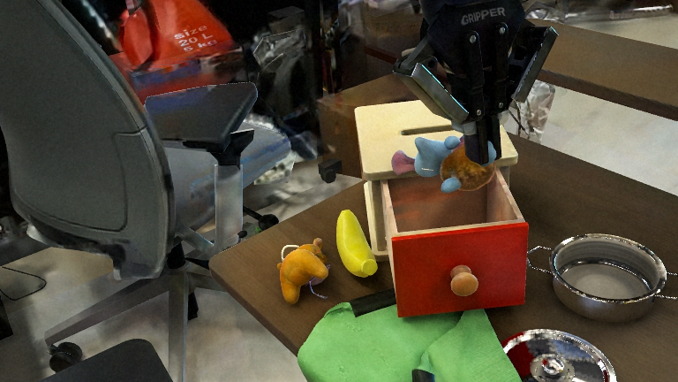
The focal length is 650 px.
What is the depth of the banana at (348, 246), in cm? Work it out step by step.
Physical size ≈ 3.2 cm
Edge pixels: (338, 251), (366, 238)
Size in pixels = sqrt((366 - 338)^2 + (251 - 238)^2) = 31 px
Depth = focal length * physical size / size in pixels = 650 * 3.2 / 31 = 67.1 cm
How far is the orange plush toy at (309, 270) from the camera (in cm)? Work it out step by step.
Physical size ≈ 4.9 cm
Edge pixels: (279, 277), (329, 266)
Size in pixels = sqrt((329 - 279)^2 + (277 - 266)^2) = 51 px
Depth = focal length * physical size / size in pixels = 650 * 4.9 / 51 = 62.5 cm
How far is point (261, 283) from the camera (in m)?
0.672
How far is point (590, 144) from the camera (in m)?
2.242
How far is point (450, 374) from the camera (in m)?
0.538
